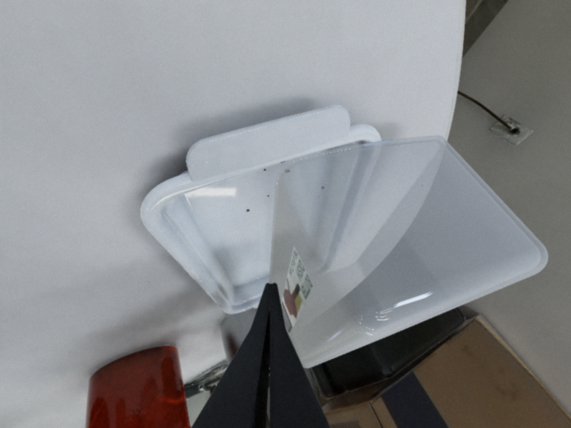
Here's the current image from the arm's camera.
| measured depth of point <549, 37> | 77.6 centimetres |
| point <539, 325> vs the clear plastic container @ <420, 231> nearer | the clear plastic container @ <420, 231> |
| point <84, 191> observed depth | 8.3 centimetres |
| point <553, 400> depth estimate | 78.8 centimetres |
| camera depth of point <163, 358> | 23.3 centimetres |
| distance from the clear plastic container @ <420, 231> to point <553, 400> | 129.5 centimetres |
| measured depth of point <60, 125> | 6.6 centimetres |
| distance camera to point <132, 44> | 6.0 centimetres |
